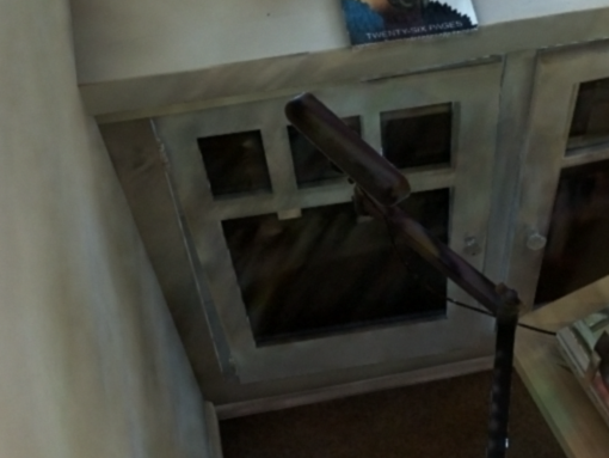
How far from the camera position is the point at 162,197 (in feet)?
5.633

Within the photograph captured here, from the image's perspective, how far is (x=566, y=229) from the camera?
198.2 cm

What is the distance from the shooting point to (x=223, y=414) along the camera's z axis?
236.0cm

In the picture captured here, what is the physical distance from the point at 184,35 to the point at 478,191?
0.558 m

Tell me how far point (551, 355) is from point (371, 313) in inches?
26.74

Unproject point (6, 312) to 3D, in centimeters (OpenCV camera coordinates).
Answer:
(-21.8, 6.2, 89.4)

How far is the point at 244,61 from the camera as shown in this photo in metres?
1.452

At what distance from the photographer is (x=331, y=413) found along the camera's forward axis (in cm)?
236.3

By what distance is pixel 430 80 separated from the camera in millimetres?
1566

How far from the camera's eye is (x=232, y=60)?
1454 millimetres

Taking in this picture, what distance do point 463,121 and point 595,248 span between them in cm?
53.7

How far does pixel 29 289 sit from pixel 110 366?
341 millimetres

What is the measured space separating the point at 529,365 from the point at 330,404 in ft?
3.117

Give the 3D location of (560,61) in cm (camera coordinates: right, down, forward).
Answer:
(34.0, -22.3, 156.0)

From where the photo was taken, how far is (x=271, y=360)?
7.253 feet

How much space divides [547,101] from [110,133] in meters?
0.594

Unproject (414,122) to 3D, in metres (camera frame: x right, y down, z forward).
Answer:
(0.155, -0.149, 1.659)

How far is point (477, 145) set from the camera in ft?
5.587
